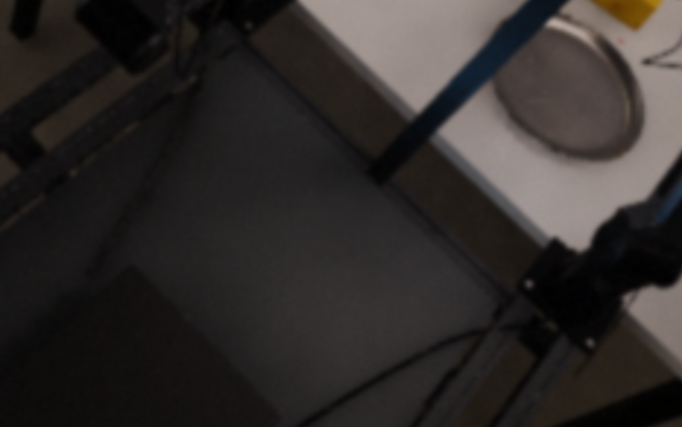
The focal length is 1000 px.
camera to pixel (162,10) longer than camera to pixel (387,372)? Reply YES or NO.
NO.
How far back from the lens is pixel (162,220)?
119.4 centimeters.
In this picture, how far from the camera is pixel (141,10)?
104.8 centimeters.
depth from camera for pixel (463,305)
132.0 centimeters.
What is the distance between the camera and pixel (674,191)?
119.7 centimeters.
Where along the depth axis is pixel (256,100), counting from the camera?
132.2 centimeters.
